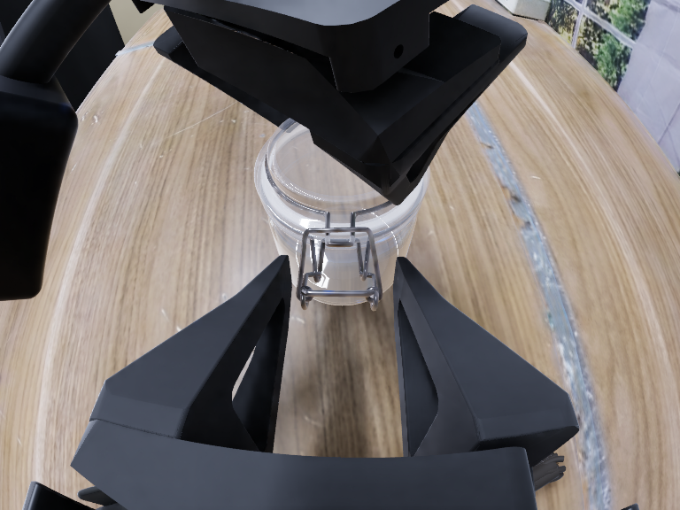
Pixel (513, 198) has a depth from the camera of 0.25 m.
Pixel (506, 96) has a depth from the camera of 0.32 m.
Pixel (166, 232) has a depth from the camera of 0.23 m.
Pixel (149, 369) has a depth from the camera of 0.05 m.
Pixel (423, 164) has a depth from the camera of 0.12 m.
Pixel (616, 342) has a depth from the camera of 0.18 m.
